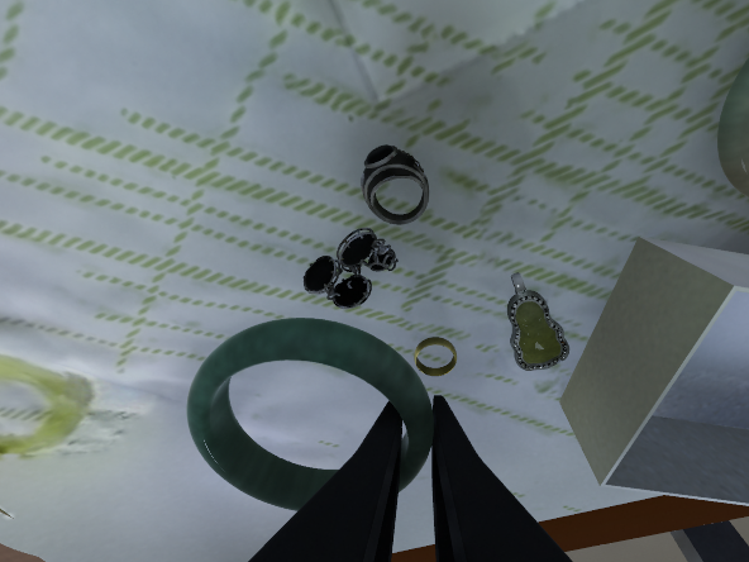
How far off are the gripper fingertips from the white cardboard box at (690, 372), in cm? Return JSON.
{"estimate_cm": 15.2}
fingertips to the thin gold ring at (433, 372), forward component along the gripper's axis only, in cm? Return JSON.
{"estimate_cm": 5.5}
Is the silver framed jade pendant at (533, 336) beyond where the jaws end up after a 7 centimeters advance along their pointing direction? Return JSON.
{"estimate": false}
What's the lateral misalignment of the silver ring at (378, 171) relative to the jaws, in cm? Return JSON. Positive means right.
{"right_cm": -1.4}
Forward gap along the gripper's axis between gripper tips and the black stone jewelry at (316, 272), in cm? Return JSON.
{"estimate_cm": 4.9}
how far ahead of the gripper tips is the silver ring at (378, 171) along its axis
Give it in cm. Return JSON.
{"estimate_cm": 3.9}
